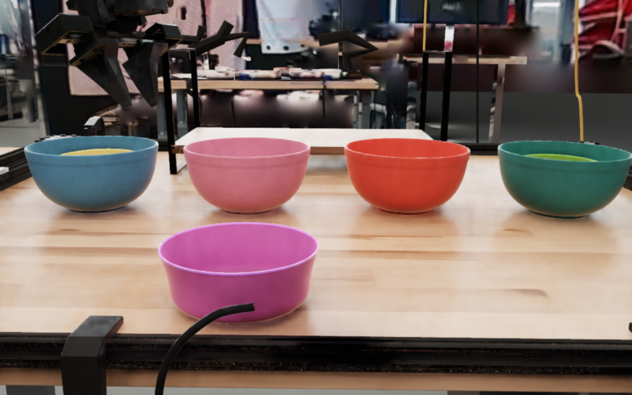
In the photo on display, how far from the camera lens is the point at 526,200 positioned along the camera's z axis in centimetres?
70.5

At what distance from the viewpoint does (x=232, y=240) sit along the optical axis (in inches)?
20.20

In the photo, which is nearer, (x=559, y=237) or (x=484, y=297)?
(x=484, y=297)

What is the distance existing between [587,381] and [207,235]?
0.301m

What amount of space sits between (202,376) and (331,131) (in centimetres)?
68.8

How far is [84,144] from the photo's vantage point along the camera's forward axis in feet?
2.571

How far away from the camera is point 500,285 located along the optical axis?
0.509m

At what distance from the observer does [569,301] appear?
18.85 inches

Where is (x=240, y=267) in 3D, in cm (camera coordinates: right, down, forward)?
(-6.3, 5.8, 51.6)

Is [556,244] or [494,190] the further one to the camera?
[494,190]

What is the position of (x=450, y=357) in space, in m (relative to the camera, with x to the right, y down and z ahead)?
(0.087, 0.103, 0.401)

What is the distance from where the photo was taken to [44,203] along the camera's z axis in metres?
0.748

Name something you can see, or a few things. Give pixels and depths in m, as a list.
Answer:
- blue bowl (107, 194): 0.680 m
- red bowl (412, 181): 0.670 m
- purple bowl (203, 266): 0.504 m
- teal bowl (553, 181): 0.668 m
- pink bowl (241, 188): 0.667 m
- wooden shelf (332, 143): 0.934 m

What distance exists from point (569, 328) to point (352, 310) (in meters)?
0.152

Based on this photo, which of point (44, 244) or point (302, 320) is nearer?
point (302, 320)

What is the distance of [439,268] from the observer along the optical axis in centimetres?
54.6

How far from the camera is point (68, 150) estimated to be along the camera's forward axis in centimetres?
77.3

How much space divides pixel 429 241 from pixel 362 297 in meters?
0.163
